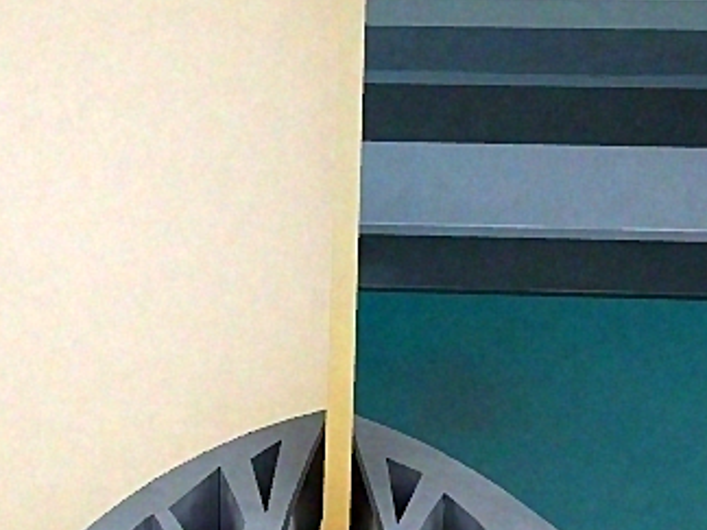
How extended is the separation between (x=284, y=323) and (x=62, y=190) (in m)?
0.057

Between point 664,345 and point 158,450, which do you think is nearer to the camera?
point 158,450

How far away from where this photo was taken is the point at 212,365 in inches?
6.34

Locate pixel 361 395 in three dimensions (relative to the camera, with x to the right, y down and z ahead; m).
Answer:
(0.005, 0.096, 0.569)

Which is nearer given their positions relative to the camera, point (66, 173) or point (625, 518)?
point (66, 173)

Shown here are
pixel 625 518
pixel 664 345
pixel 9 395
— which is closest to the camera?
pixel 9 395

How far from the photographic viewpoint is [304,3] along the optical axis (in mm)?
167

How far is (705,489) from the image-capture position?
1.801 feet

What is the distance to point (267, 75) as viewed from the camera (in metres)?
0.165

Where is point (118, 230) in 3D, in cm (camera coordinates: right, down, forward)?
(-5.1, -0.8, 16.2)

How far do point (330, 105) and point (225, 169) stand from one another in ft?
0.087

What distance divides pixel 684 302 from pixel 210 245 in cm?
54.3

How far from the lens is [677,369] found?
59.3cm

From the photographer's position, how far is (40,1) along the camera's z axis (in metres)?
0.165

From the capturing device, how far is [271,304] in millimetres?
162

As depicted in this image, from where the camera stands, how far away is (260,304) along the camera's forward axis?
162mm

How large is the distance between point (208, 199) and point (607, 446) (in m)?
0.471

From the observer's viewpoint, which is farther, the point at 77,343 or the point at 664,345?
the point at 664,345

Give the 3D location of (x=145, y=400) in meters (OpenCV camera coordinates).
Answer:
(-0.044, 0.029, 0.160)

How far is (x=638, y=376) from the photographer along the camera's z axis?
0.589m

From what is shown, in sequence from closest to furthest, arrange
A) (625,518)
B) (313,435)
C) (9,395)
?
1. (313,435)
2. (9,395)
3. (625,518)

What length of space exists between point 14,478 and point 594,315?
0.522 metres

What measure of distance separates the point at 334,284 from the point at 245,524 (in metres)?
0.026
